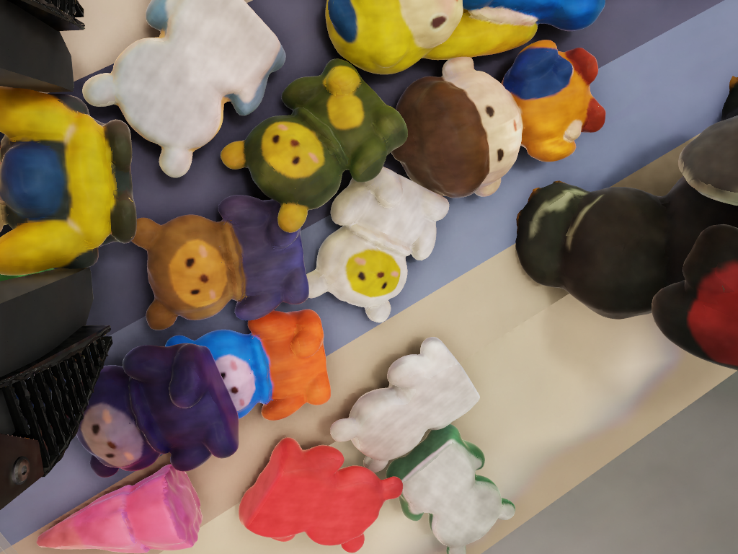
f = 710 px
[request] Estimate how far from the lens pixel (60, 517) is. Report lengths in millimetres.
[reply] 243 mm
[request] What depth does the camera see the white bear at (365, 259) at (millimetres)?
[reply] 244 mm
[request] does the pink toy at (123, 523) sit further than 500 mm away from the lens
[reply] no
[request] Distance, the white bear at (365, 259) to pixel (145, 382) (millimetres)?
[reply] 82 mm
